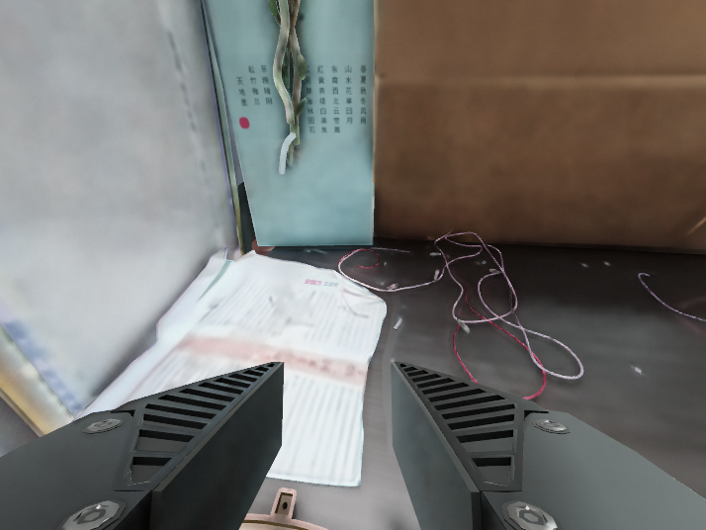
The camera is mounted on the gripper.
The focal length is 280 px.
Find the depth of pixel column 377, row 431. 0.157 m
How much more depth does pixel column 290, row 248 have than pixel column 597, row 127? 0.100 m
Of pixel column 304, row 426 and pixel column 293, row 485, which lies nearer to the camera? Pixel column 293, row 485
